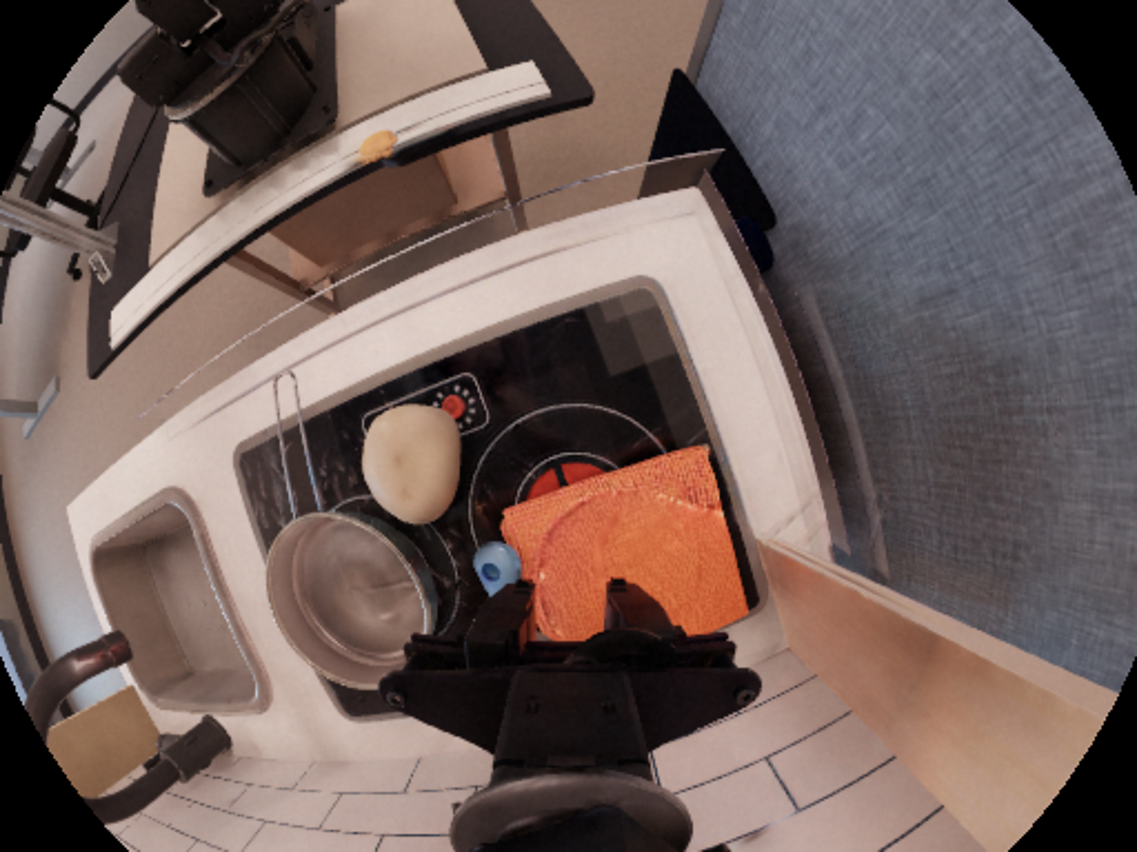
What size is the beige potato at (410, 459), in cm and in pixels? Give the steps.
Actual span ≈ 5.3 cm
Edges: (410, 403), (410, 523)
Span in pixels = 523 - 403 = 120 px
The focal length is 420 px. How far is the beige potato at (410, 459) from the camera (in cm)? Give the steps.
Distance = focal length × actual span / span in pixels = 420 × 5.3 / 120 = 18.6 cm
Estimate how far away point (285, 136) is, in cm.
19.2
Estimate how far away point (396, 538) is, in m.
0.19
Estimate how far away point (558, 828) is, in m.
0.04
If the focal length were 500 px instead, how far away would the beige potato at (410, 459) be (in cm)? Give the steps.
Distance = focal length × actual span / span in pixels = 500 × 5.3 / 120 = 22.1 cm
